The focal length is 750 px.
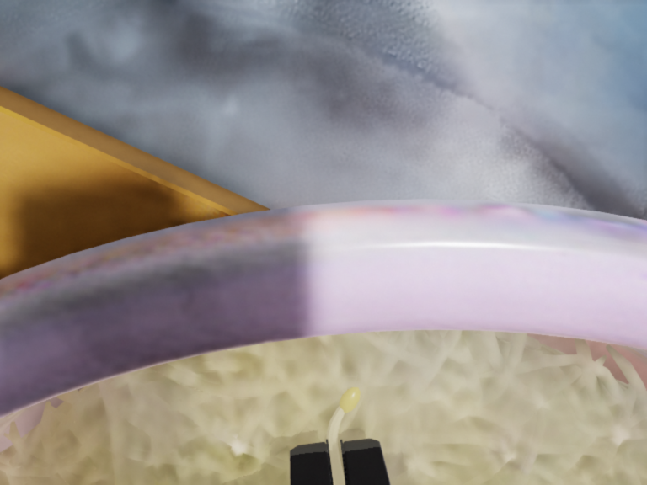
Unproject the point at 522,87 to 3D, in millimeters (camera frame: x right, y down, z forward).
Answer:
(64, -50, 241)

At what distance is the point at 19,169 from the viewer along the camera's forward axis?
22.0 centimetres

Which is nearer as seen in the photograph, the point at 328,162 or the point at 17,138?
the point at 17,138

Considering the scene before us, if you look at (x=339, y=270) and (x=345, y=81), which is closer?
(x=339, y=270)

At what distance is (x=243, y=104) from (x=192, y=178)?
2.9 cm

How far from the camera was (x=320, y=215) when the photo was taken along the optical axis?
0.109 metres

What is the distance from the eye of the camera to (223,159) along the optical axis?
0.244m

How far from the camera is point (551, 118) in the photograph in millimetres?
245

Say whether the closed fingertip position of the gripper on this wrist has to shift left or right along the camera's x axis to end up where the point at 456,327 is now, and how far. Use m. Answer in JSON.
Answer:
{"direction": "right", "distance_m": 0.017}

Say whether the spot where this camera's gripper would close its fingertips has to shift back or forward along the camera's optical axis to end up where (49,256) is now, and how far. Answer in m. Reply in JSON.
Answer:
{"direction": "forward", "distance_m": 0.053}

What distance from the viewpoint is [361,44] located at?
0.234 metres

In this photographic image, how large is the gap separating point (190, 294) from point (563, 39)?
0.577 feet

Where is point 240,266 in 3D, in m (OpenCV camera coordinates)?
(-0.012, 0.003, 0.106)

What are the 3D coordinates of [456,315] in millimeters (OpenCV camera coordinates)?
(20, 11, 110)

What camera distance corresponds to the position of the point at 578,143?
0.248 meters

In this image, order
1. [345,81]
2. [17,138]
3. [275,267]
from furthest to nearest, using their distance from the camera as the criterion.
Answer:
[345,81] > [17,138] > [275,267]

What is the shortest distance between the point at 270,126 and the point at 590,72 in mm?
104

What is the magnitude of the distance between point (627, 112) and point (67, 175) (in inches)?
7.00

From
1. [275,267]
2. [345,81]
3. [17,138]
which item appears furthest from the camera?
[345,81]

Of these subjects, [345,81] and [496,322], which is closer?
[496,322]

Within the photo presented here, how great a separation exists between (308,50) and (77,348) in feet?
0.490

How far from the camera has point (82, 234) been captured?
0.745 ft

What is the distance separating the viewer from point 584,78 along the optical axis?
0.241m

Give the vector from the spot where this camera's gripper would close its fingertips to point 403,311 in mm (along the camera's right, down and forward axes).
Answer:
(9, -38, -67)

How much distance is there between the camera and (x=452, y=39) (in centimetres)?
23.5

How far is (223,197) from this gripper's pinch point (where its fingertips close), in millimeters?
93
